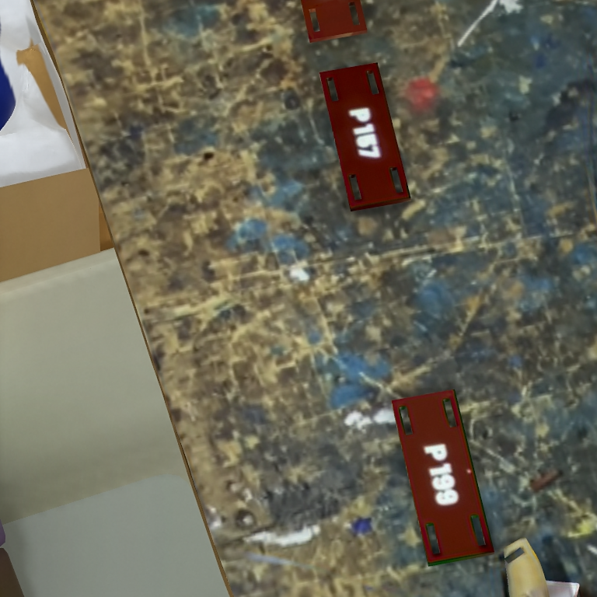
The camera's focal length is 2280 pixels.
Estimate the distance that separates point (58, 120) and point (445, 504). Give it in metres. Round it. Just the number. -> 0.9
What's the range from the camera to point (58, 120)? Give it in metres. Round it. Just the number. -> 1.9
I want to know how far point (26, 147) is from the camera. Give it in metres. Round it. Just the number. -> 1.8
Point (22, 68) to point (428, 514), how far? Give it in metres. Round it. Just the number. -> 1.0
Point (428, 514): more than 0.78 metres from the lens or not? (yes/no) -> yes
